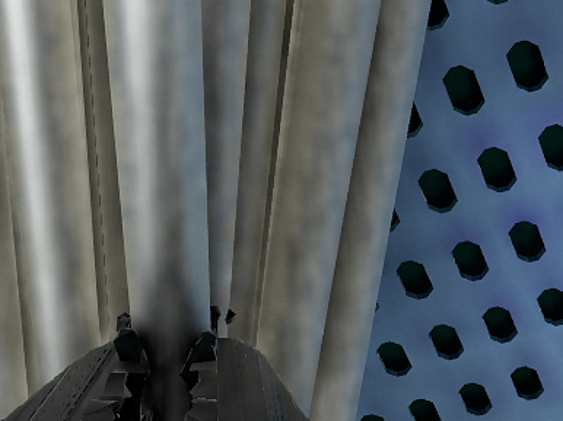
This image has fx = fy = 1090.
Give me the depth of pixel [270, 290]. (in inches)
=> about 3.8 inches
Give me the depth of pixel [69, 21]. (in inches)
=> about 3.2 inches
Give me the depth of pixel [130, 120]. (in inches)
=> about 2.7 inches
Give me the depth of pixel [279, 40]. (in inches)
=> about 3.3 inches
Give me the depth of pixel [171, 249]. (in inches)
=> about 2.9 inches
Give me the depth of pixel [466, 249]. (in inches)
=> about 5.6 inches
